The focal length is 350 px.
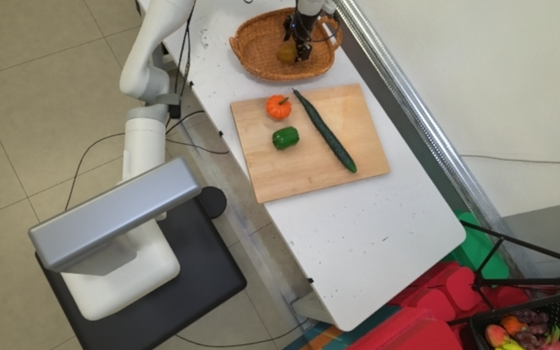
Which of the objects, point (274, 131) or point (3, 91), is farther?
point (3, 91)

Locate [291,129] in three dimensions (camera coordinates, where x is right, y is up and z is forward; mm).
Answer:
(34, 145, 1152)

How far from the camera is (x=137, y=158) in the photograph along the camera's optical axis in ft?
2.603

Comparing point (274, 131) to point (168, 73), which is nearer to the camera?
point (274, 131)

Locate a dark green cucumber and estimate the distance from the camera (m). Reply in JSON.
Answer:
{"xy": [318, 120], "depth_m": 1.218}

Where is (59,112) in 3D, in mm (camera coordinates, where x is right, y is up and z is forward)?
(-1012, 286, 1599)

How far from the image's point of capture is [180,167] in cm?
49.0

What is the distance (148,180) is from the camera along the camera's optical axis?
1.554ft

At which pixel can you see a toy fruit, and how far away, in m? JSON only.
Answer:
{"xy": [552, 347], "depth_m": 1.150}

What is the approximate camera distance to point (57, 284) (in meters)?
1.229

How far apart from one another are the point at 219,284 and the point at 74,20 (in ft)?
4.837

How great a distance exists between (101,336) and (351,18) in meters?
1.539

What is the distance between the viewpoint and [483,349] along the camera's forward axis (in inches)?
46.03

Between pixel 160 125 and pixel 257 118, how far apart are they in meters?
0.418

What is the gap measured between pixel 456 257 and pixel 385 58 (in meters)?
0.836

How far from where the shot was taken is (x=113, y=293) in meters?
0.664

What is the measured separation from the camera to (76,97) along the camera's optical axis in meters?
1.639

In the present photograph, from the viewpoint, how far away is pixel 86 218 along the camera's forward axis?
441mm
